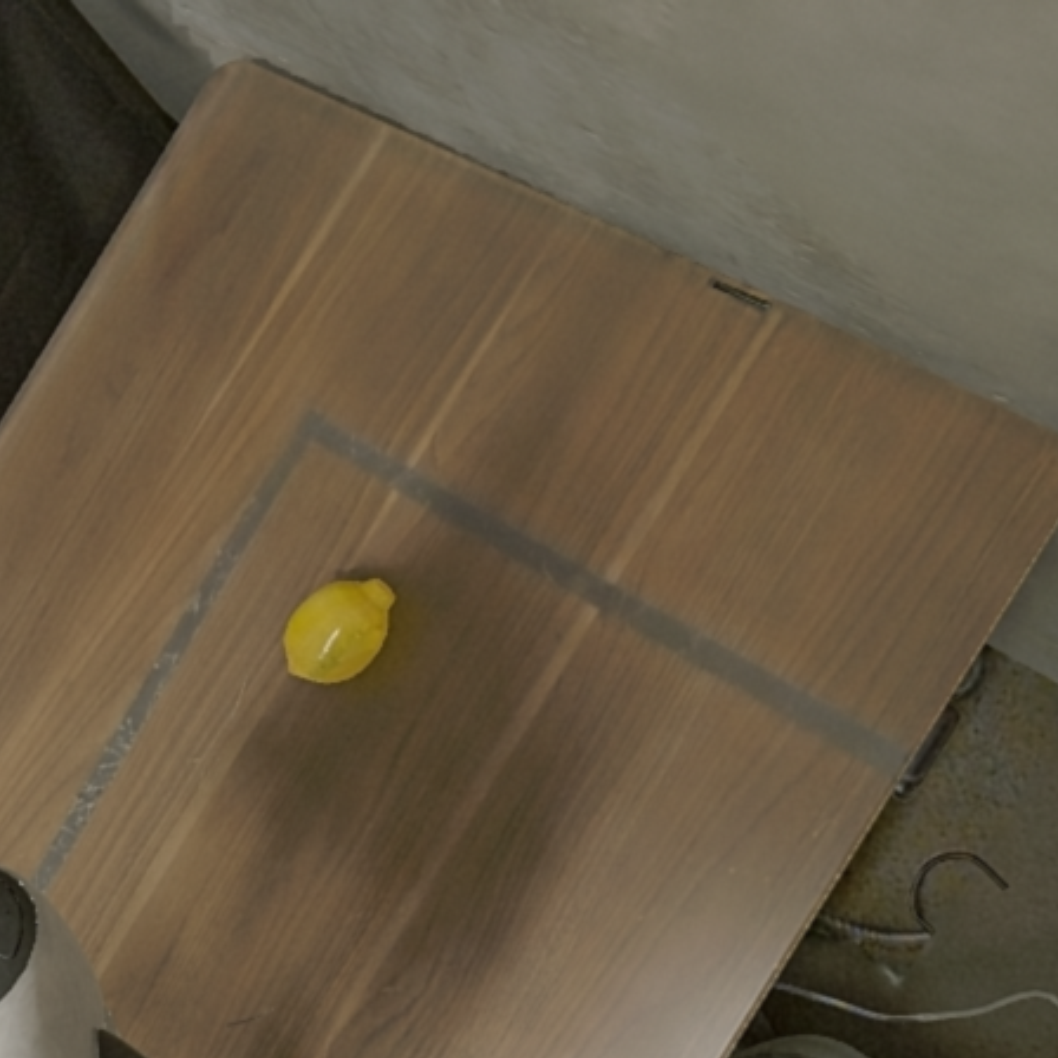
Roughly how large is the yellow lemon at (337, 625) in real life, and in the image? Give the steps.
Actual span ≈ 7.0 cm
Opposite edges: (325, 682), (347, 581)
Span in pixels = √((347 - 325)² + (682 - 581)²) = 103 px
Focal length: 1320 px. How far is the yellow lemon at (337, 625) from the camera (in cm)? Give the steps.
Distance = focal length × actual span / span in pixels = 1320 × 7.0 / 103 = 89.7 cm
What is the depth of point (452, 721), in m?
0.91
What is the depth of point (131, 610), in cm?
101.3
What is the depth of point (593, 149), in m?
0.83
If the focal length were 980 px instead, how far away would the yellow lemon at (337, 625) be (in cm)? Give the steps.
Distance = focal length × actual span / span in pixels = 980 × 7.0 / 103 = 66.6 cm
